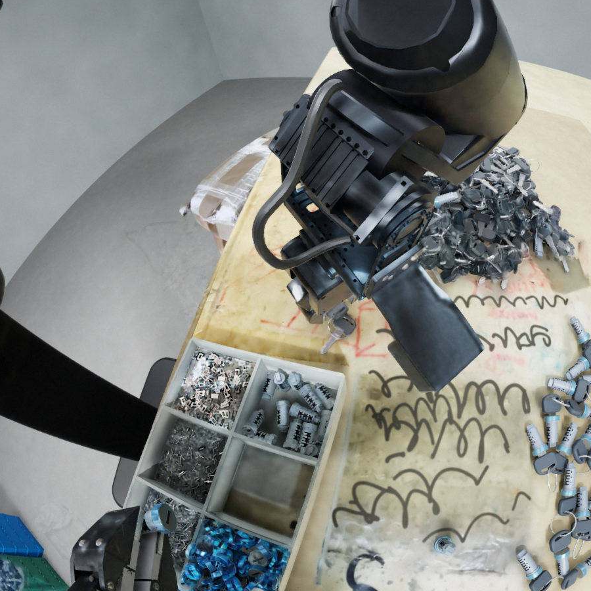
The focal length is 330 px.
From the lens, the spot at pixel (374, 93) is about 14.3 centimeters away.
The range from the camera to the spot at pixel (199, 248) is 173.7 centimeters.
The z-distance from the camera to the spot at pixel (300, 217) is 23.5 centimeters.
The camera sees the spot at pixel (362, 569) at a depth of 22.7 centimeters.
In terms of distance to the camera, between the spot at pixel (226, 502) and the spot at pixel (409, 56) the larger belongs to the spot at pixel (226, 502).
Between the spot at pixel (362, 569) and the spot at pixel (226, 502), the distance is 15.0 centimeters.
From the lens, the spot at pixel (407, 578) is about 21.2 centimeters away.
